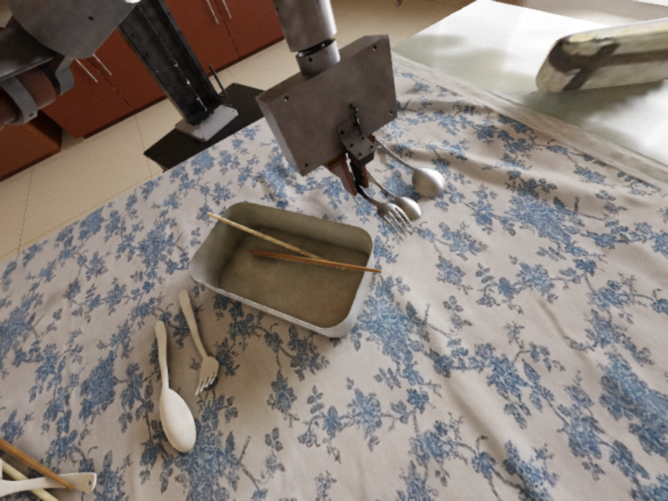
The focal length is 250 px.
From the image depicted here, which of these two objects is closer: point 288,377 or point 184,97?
point 288,377

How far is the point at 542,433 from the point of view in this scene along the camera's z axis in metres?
0.218

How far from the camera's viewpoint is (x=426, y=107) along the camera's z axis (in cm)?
45.7

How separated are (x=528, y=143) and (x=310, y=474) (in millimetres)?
514

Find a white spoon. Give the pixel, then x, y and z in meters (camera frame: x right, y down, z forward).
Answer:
[183,422], at (-0.160, 0.183, 0.262)

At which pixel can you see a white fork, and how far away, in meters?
[207, 369], 0.296 meters

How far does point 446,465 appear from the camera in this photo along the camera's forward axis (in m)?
0.218

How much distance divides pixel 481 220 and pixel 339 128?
22.0cm

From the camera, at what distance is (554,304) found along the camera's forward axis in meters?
0.263

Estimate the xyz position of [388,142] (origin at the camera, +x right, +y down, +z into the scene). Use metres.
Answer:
(0.094, -0.187, 0.425)

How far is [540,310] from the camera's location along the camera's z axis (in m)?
0.263

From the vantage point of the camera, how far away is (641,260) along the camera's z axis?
26.9cm

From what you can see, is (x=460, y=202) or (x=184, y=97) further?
(x=184, y=97)

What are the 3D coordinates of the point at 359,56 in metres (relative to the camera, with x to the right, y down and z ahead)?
(0.025, -0.193, 0.244)

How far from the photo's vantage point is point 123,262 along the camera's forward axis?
0.411 metres

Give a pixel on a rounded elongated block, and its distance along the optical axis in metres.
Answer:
(585, 52), 0.362 metres

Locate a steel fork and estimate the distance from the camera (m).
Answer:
[387, 207], 0.322 m

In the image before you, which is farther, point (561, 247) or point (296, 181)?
point (296, 181)

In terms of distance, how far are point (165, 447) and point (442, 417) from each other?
29.4cm

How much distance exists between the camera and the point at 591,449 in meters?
0.207

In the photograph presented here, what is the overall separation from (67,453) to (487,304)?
1.670 ft
